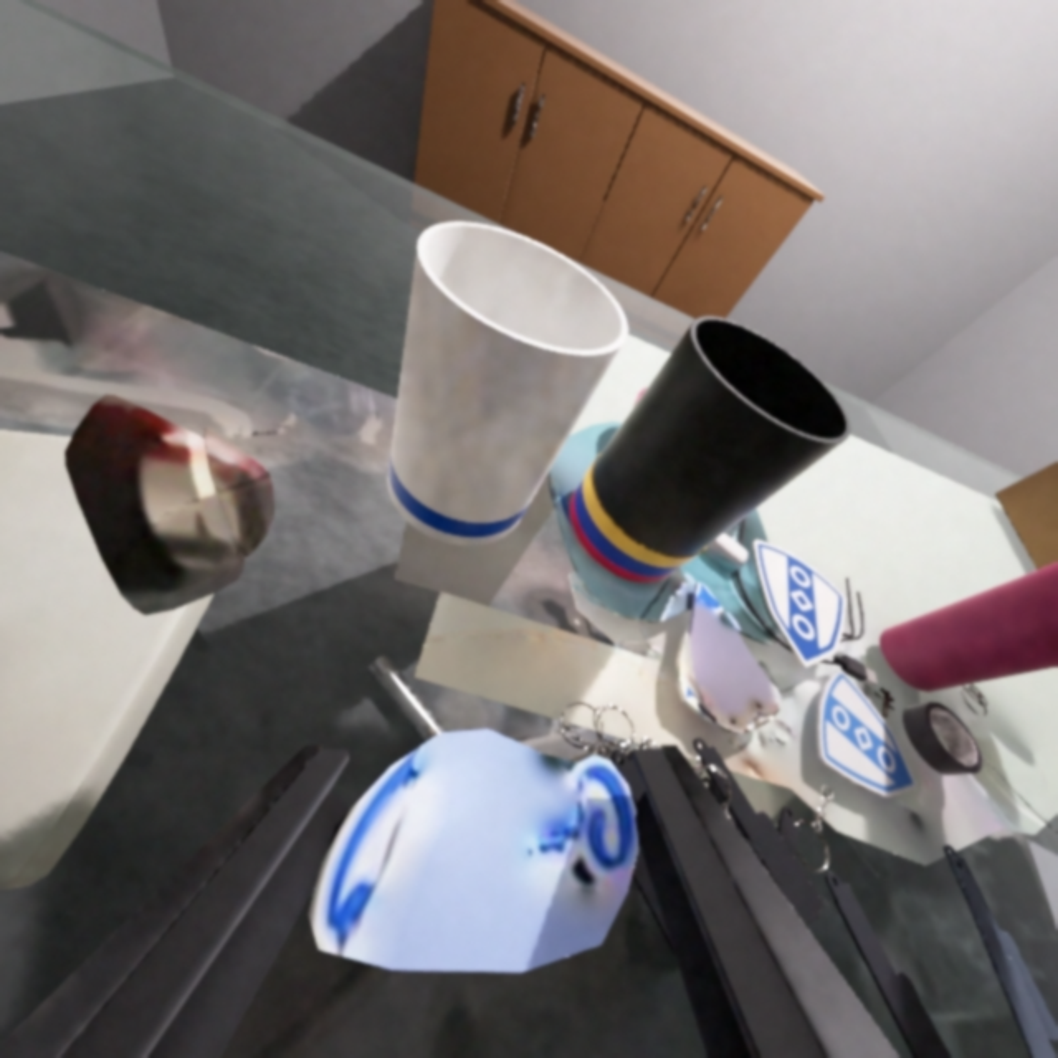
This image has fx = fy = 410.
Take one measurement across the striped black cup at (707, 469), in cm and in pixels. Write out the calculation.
True size ≈ 9.7 cm
Edges: (646, 389), (745, 517)
Apparent size = √((745 − 646)² + (517 − 389)²) = 162 px
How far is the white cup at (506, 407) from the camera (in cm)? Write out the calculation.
True size ≈ 17.5 cm
Edges: (489, 542), (528, 238)
Apparent size = √((528 − 489)² + (542 − 238)²) = 306 px
Distance = focal length × true size ÷ apparent size = 410 × 17.5 ÷ 306 = 23.4 cm
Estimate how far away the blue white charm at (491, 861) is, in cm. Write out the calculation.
True size ≈ 7.0 cm
Edges: (342, 826), (626, 894)
Apparent size = √((626 − 342)² + (894 − 826)²) = 292 px
Distance = focal length × true size ÷ apparent size = 410 × 7.0 ÷ 292 = 9.8 cm
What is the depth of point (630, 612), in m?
0.29
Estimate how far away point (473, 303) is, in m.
0.24
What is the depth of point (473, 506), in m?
0.24
